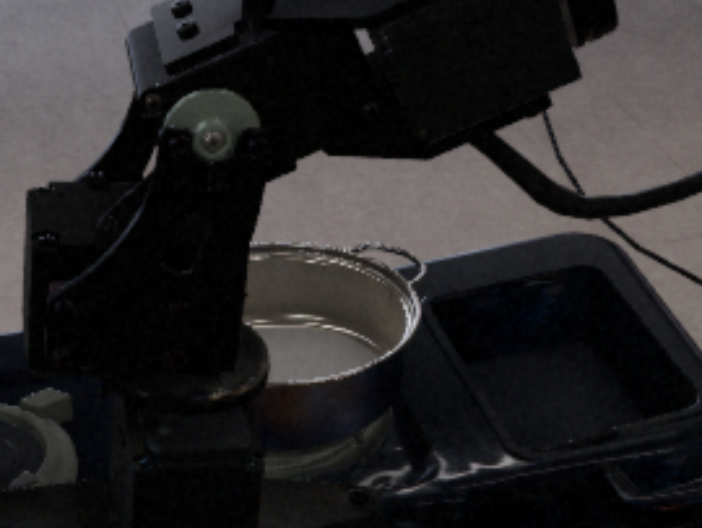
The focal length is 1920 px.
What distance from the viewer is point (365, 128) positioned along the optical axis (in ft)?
1.30

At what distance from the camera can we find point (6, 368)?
72.4 cm

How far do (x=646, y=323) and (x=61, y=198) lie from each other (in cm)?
37.7

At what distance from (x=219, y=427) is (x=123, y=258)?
0.05 metres

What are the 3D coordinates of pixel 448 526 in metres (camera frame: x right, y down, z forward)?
(0.033, 0.089, 0.657)

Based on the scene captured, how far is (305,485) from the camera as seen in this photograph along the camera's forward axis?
468 mm

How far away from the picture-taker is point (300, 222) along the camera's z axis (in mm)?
2352

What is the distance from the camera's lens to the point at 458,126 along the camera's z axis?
380 millimetres

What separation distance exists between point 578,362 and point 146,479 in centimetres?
40.1

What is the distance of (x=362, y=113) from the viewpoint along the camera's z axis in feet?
1.30

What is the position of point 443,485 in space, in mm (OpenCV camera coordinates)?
(31, 76, 664)

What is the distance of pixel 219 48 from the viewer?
384mm

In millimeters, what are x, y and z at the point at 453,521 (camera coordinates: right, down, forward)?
(35, 87, 657)

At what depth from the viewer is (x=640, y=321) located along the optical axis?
2.462 ft

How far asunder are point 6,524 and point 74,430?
0.834 feet

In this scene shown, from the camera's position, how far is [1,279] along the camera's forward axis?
2.24m
